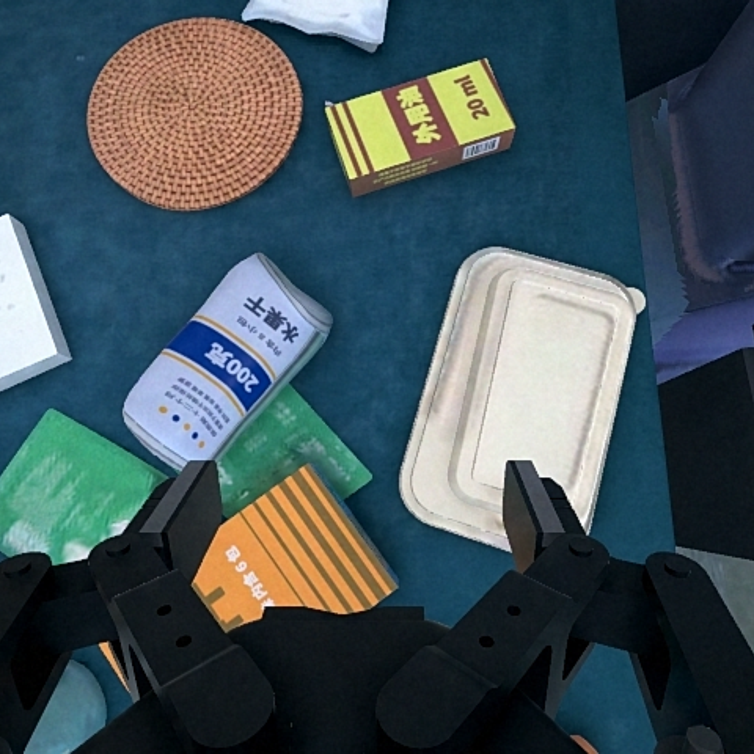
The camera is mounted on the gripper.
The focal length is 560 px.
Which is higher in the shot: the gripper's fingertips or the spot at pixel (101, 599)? the gripper's fingertips
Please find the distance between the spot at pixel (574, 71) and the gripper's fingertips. about 0.383m
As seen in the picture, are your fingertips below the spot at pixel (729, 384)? yes
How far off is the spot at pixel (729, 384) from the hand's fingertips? about 0.327m
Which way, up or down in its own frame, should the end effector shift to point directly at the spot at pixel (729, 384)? down
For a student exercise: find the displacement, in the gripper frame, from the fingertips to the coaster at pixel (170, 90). 0.155m to the left, 0.141m up, 0.308m forward
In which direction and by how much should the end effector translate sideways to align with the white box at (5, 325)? 0.244m to the left
